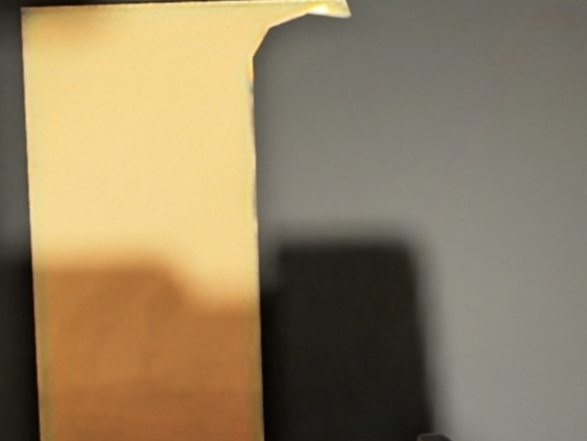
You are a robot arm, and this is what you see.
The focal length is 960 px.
depth of the point at (98, 113)
Options: 18.0 cm | 26.3 cm | 38.3 cm | 12.3 cm
Answer: 12.3 cm
What's the camera depth reading for the point at (251, 101)?
Options: 84.2 cm | 23.7 cm | 12.5 cm | 44.7 cm
Answer: 12.5 cm
How long would a straight line from the point at (251, 101) to the point at (244, 184) be, in centimeters?
Answer: 1.1 cm
How far back from the lens is the point at (307, 381)?
Options: 7.1 cm | 13.3 cm | 24.8 cm | 3.8 cm
Answer: 13.3 cm
Please report the distance between the lens and the point at (244, 184).
Options: 12.6 cm | 7.0 cm
Answer: 12.6 cm
How far is the point at (246, 242) from where the picture was taken?
Options: 12.7 cm | 6.1 cm
Answer: 12.7 cm
